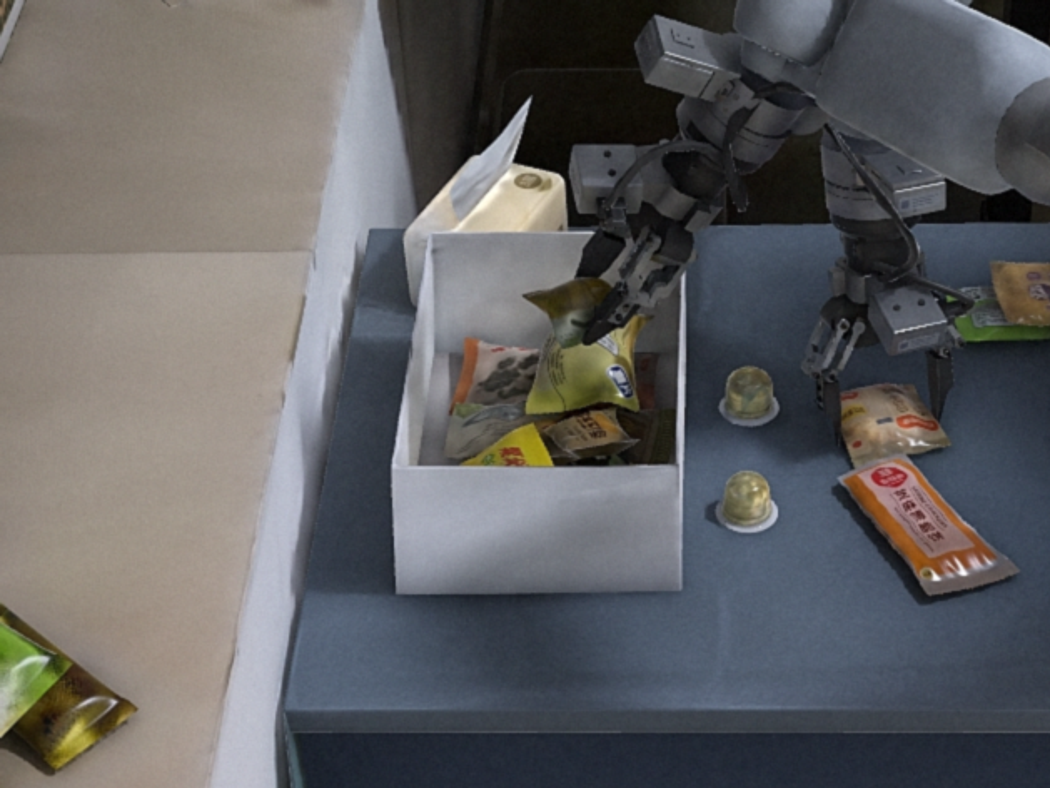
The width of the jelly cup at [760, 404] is 4 centimeters.
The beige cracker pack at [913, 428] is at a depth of 192 centimeters.
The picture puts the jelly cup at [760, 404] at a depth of 194 centimeters.
